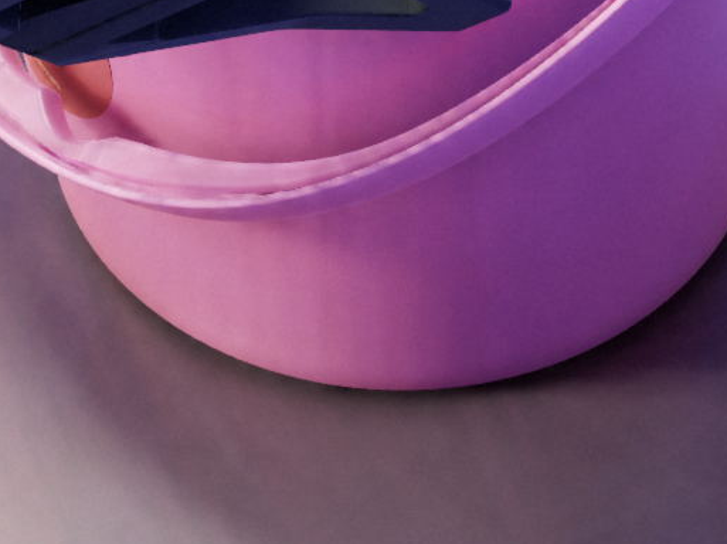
How far away from the viewer does the point at [155, 398] sit? Measure in centimetres.
87.9 centimeters
Quick one: depth of the point at [350, 99]? Measure in centimetres.
78.5 centimeters
Tell me the distance from the viewpoint to the point at [629, 500]. Measure in centimetres.
86.0 centimeters
